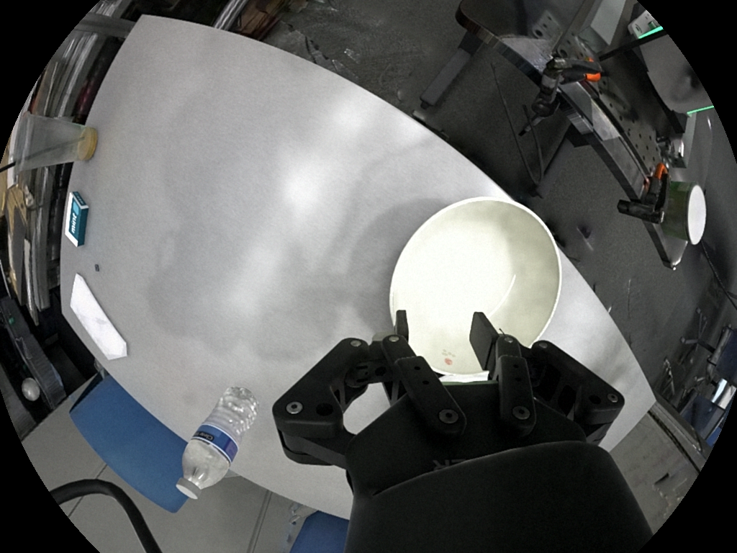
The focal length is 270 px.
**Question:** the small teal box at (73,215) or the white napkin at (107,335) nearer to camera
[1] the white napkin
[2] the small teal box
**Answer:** [2]

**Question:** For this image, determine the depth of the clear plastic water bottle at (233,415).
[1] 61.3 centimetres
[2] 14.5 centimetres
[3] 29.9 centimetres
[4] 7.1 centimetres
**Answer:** [3]

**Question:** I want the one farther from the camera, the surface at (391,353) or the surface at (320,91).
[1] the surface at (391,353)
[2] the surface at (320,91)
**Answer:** [2]

